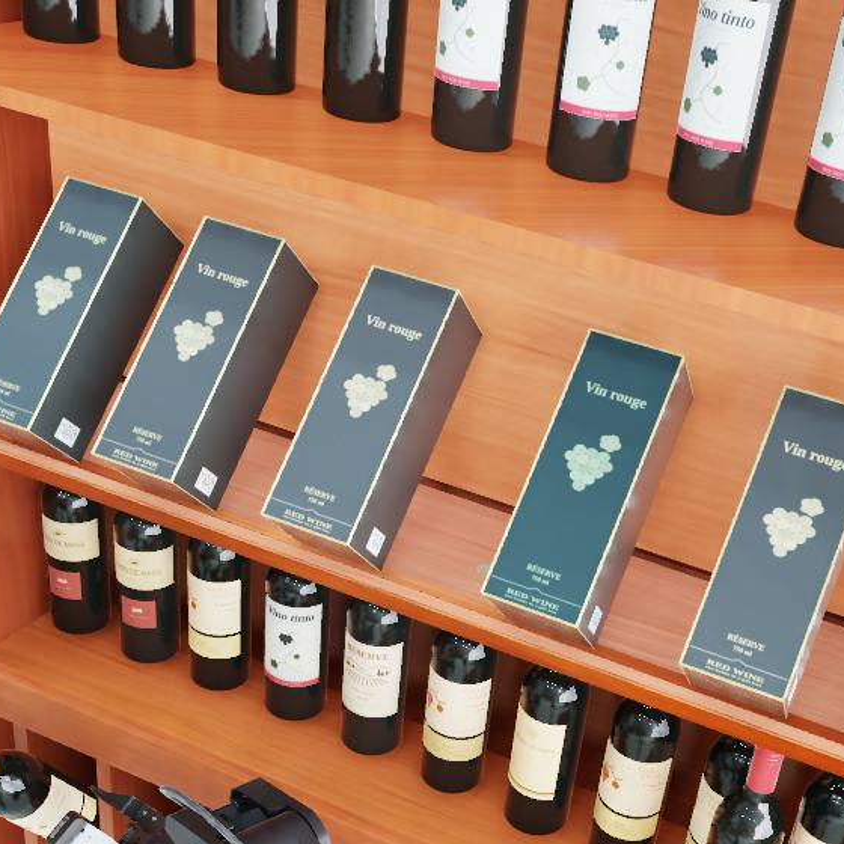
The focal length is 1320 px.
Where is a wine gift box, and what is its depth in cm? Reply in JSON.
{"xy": [621, 461], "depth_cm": 117.8}
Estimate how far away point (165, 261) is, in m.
1.42
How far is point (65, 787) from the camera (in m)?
1.52
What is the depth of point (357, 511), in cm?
121.4
